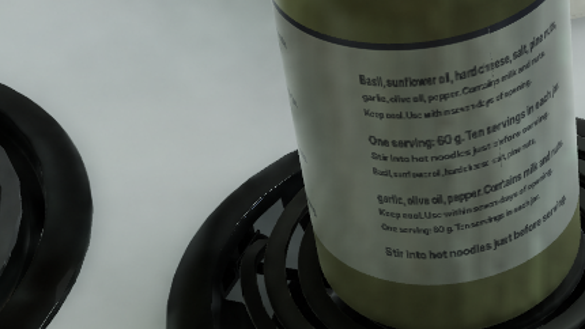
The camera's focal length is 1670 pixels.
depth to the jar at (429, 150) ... 46 centimetres
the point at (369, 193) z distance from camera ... 48 centimetres
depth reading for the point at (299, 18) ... 46 centimetres
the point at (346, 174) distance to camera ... 48 centimetres
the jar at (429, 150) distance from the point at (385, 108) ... 2 centimetres
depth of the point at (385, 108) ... 46 centimetres
